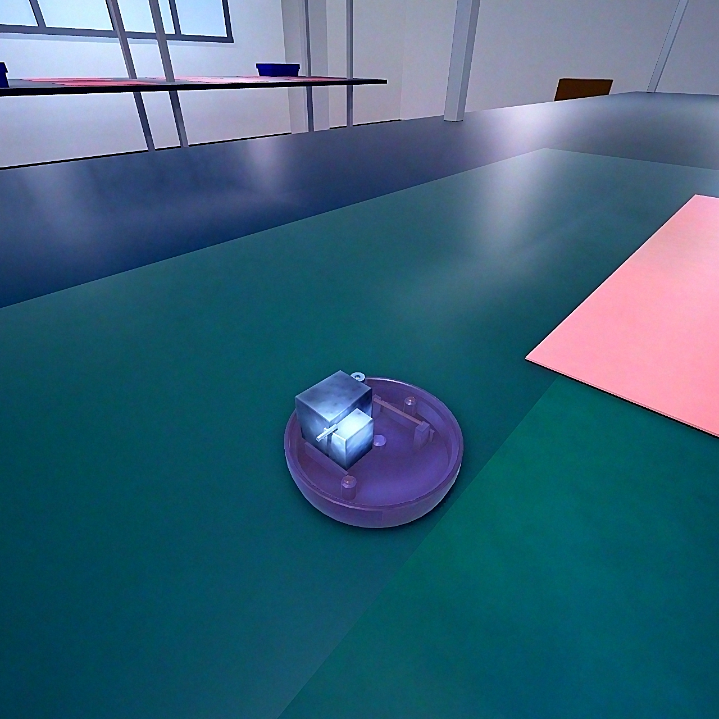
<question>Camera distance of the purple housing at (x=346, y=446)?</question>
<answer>138 mm</answer>
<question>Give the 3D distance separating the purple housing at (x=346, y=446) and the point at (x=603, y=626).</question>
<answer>88 mm</answer>
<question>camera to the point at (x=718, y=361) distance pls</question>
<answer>210 mm</answer>
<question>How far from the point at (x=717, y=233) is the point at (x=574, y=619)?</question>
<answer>418 mm</answer>
